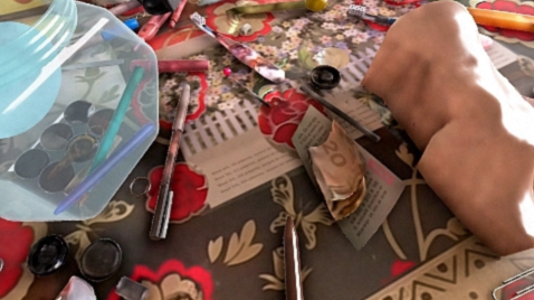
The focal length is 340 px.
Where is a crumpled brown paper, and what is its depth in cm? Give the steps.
Pixel: (326, 161)
Endpoints: (327, 137), (356, 206)
Span in the image = sqrt((356 - 327)^2 + (206 - 137)^2) = 75 px
Physical span ≈ 5.5 cm
Depth = focal length * physical span / span in the image = 340 * 5.5 / 75 = 24.9 cm
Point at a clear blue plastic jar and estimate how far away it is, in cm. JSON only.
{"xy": [34, 86], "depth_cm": 16.6}
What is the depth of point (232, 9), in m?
0.370
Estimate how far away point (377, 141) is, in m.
0.263
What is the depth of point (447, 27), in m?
0.210
